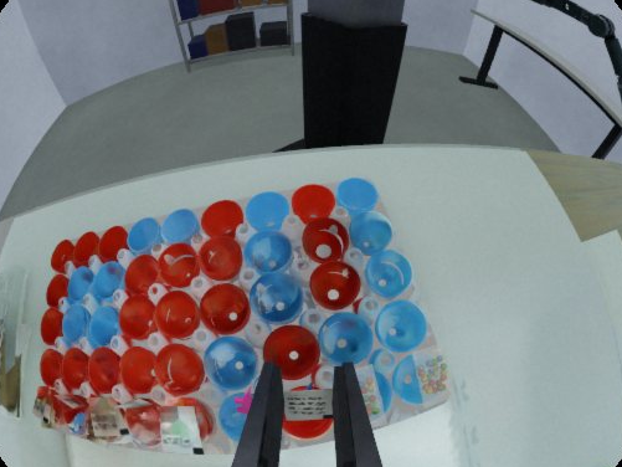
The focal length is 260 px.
Query: From where this photo was taken, how far away is the red capsule at (72,378)? Use millimetres.
Result: 112mm
Query: i need the depth for the paper slip at (308,400)
Use millimetres.
Result: 95mm
Query: Which of the point at (313,245) and the point at (298,319) is the camera farther from?
Result: The point at (313,245)
Query: Measure how far the red capsule at (72,378) and the blue capsule at (258,242) are from each other. Use millimetres.
Result: 177mm
Query: Guess how far the blue capsule at (258,242) is from the lens. Use millimetres.
Result: 171mm
Query: For the point at (106,427) and the point at (47,340), whose distance to the camera is larger?
Result: The point at (47,340)
Query: What's the camera depth reading for the point at (302,362)? Use millimetres.
Result: 141mm
Query: how far is it the paper slip at (308,400) to the point at (313,245)
Use millimetres.
Result: 105mm
